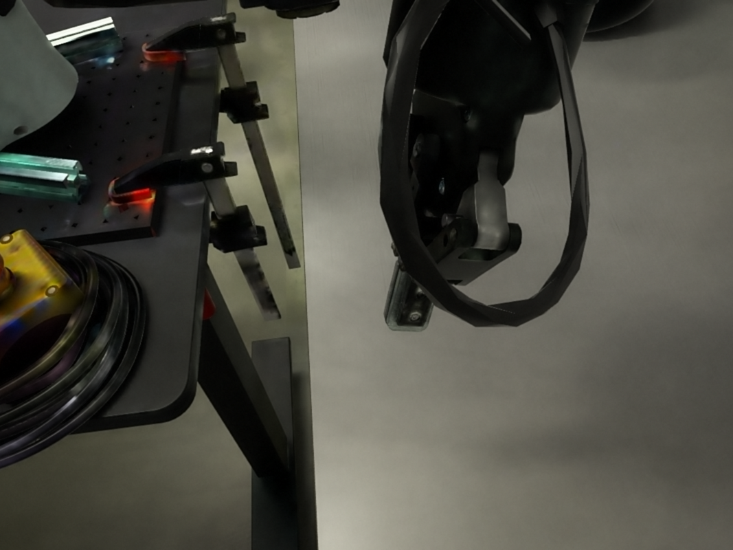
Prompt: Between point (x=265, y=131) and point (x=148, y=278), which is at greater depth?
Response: point (x=265, y=131)

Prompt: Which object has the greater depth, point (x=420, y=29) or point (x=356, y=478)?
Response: point (x=356, y=478)

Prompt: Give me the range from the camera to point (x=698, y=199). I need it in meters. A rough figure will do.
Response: 0.54

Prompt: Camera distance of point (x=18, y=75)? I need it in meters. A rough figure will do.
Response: 0.52

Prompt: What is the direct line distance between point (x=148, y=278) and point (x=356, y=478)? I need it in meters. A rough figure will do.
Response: 0.22

